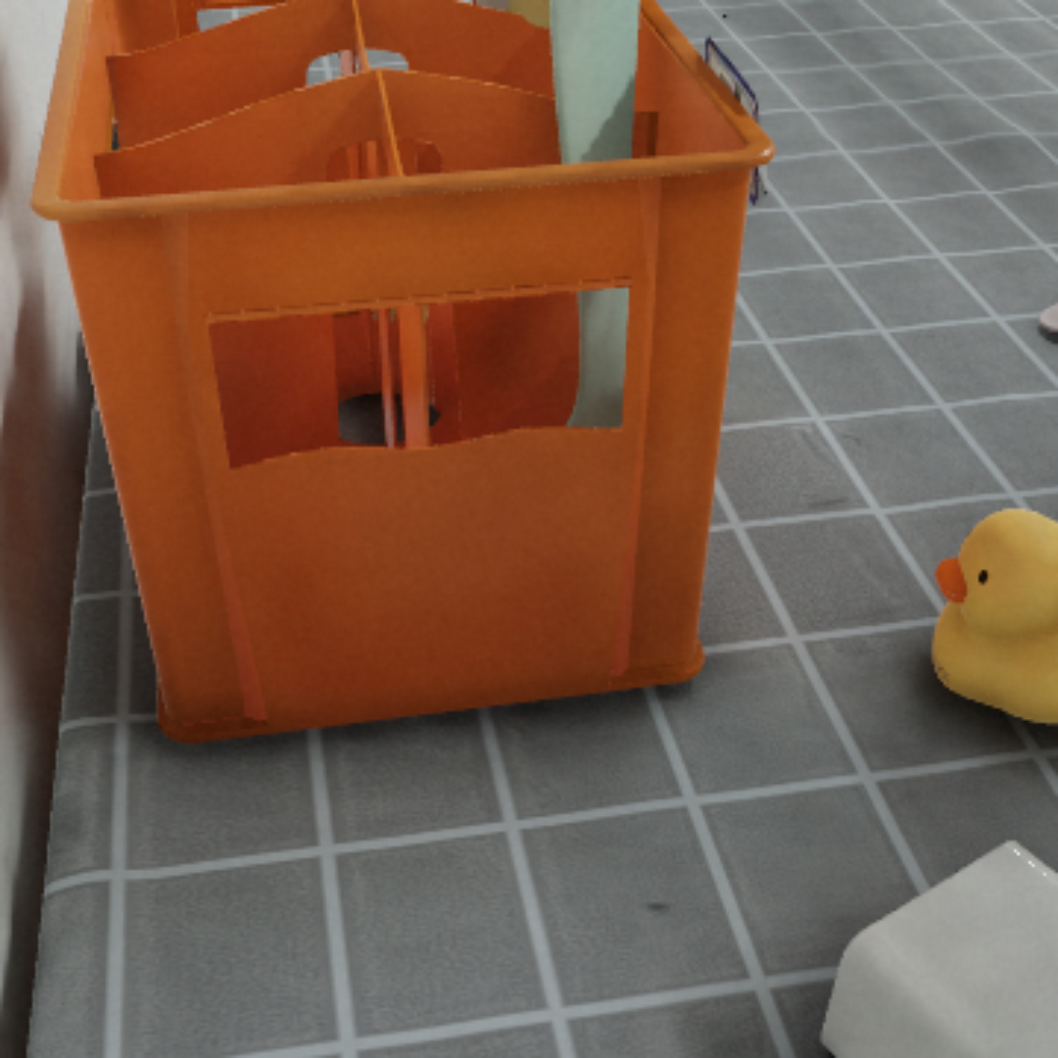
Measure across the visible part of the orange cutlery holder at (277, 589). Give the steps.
Real span ≈ 12.4 cm
Opposite edges: (91, 371), (728, 371)
Span in pixels = 728 - 91 = 637 px
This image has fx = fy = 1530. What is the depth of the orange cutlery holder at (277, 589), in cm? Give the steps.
Distance = focal length * real span / span in pixels = 1530 * 12.4 / 637 = 29.8 cm
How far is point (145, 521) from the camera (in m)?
0.306
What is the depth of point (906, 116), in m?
0.642
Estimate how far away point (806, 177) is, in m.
0.593
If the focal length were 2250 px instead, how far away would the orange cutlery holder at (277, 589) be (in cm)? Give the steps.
Distance = focal length * real span / span in pixels = 2250 * 12.4 / 637 = 43.8 cm
